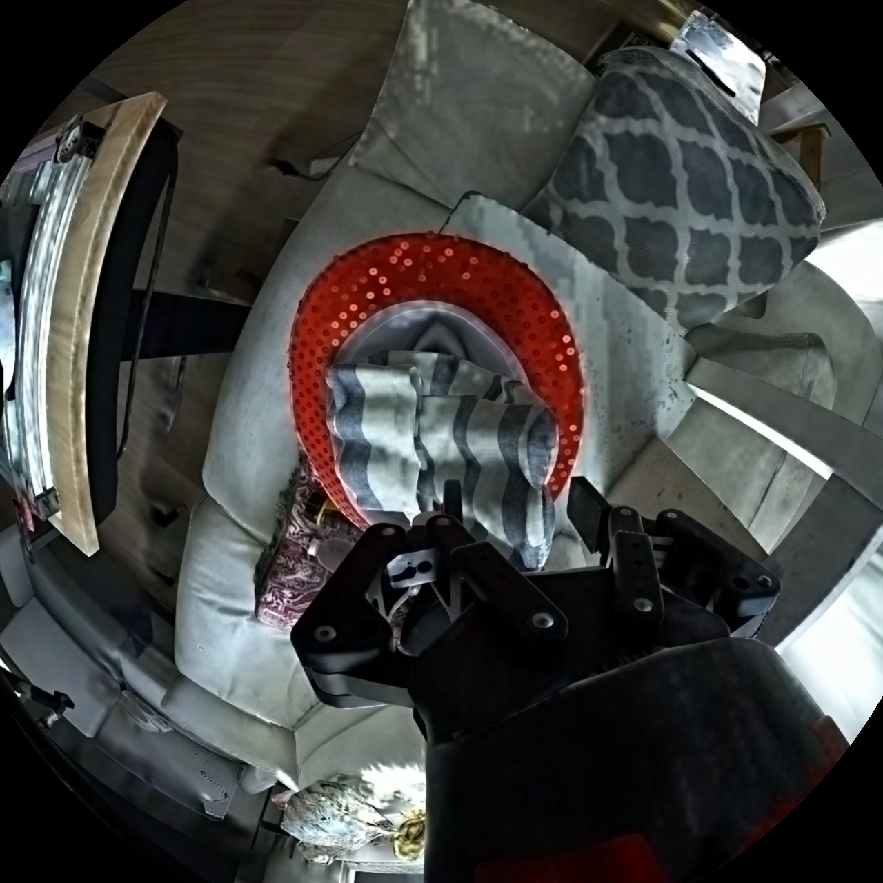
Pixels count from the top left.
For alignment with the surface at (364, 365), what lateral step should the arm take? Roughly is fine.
My estimate is 8 centimeters left.

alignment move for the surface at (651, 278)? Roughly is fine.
24 centimeters right and 17 centimeters up.

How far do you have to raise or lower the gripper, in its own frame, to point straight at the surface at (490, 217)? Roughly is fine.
It's 18 centimeters up.

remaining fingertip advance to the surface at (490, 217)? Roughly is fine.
14 centimeters ahead.

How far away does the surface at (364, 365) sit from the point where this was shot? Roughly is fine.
It's 20 centimeters away.

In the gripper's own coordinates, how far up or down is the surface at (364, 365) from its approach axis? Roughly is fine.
Estimate: 6 centimeters up.

